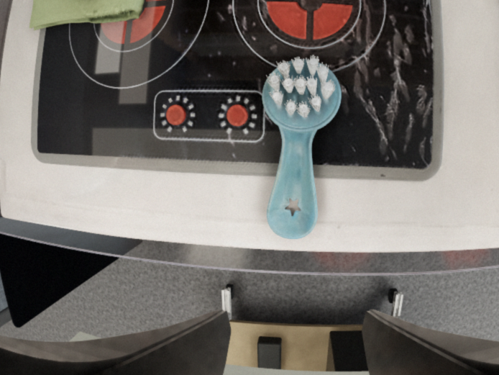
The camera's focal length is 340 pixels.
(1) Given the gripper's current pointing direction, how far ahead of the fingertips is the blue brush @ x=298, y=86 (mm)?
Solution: 87 mm
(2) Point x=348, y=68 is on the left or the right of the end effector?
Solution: right
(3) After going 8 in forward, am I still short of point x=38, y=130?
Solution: no
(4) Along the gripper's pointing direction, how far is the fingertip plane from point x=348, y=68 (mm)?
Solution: 120 mm
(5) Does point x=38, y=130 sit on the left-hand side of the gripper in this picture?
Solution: yes
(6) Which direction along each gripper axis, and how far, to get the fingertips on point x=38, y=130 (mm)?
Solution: 184 mm left, 30 mm up and 110 mm forward
